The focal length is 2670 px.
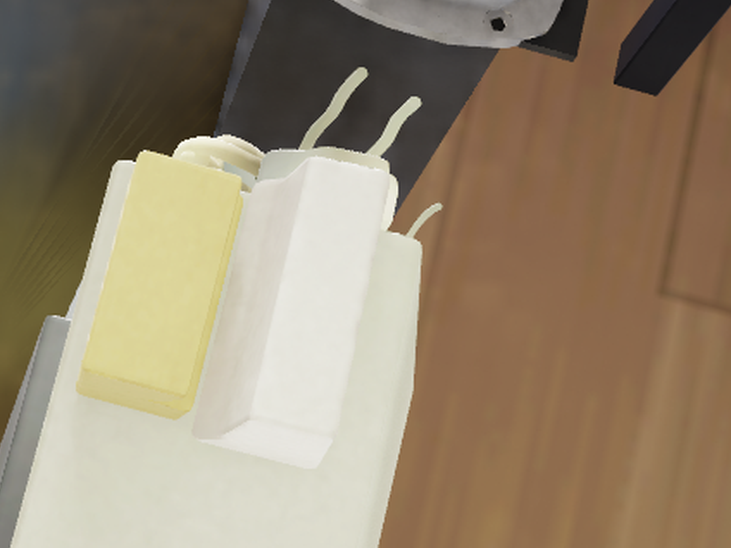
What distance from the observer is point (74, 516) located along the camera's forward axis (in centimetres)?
111.3

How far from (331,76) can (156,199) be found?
605 millimetres

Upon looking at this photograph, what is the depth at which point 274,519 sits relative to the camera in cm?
112.8

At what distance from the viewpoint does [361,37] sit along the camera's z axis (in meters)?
1.639

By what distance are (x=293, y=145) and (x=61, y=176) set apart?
18.1 centimetres

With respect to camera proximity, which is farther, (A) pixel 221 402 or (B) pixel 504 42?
(B) pixel 504 42

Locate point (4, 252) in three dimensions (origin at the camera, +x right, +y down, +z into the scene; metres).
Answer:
(-0.254, -0.015, 1.876)

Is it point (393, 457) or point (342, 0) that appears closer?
point (393, 457)

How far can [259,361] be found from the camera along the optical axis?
43.08 inches

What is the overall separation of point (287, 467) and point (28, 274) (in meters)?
0.771

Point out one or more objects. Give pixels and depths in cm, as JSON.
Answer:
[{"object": "yellow carton", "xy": [188, 200], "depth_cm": 111.6}]

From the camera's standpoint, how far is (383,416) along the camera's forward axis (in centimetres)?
115.2

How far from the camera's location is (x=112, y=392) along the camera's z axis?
110.9cm

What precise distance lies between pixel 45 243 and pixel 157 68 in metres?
0.160

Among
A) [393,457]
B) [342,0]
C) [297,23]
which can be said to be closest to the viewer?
[393,457]

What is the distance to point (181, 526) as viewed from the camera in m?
1.120

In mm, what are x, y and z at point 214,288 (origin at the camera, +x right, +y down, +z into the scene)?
(-63, 6, 1107)

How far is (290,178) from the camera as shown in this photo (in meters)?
1.140
